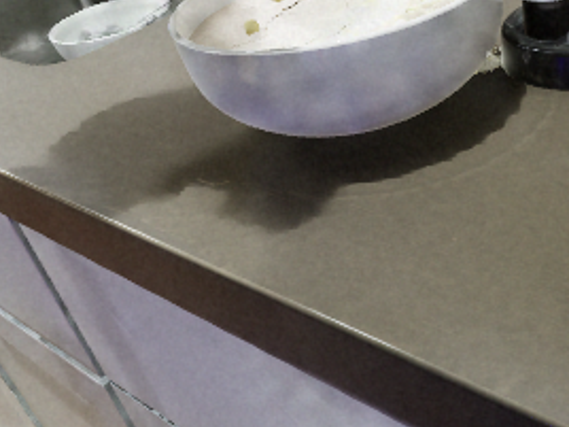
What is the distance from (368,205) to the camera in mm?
322

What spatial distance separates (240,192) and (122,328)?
17.6 centimetres

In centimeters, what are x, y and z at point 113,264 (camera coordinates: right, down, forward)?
(-8.2, 2.5, 40.2)

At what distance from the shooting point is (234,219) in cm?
34.2

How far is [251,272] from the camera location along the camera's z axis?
306mm

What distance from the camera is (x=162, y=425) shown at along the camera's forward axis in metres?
0.567

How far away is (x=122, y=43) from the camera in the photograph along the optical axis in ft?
1.938

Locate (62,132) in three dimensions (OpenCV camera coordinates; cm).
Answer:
(-12.6, -4.9, 47.3)

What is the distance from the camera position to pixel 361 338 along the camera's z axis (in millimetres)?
258

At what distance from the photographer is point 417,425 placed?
26.5 centimetres

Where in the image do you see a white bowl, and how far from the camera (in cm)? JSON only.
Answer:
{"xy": [328, 86], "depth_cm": 31.0}

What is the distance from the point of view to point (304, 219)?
32.6cm

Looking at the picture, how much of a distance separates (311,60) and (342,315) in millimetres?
105

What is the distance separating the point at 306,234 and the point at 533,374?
0.124 meters

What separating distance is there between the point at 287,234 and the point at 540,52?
0.160 meters
